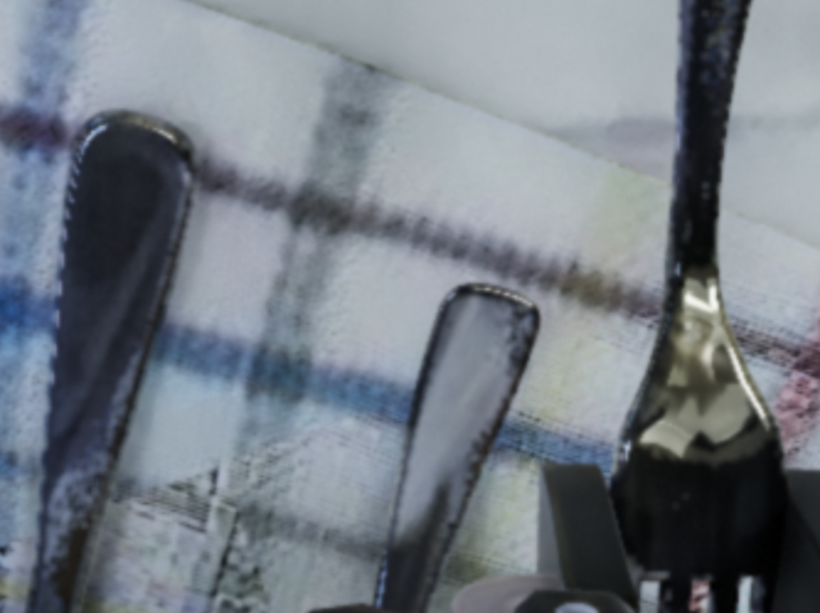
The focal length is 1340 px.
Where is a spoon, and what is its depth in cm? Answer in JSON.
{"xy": [483, 375], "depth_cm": 22.5}
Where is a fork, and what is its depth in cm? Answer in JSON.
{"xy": [673, 523], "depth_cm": 15.5}
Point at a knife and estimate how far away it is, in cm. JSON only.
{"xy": [89, 387], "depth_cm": 21.9}
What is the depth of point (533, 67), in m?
0.20
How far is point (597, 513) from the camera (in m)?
0.15
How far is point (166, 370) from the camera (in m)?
0.22
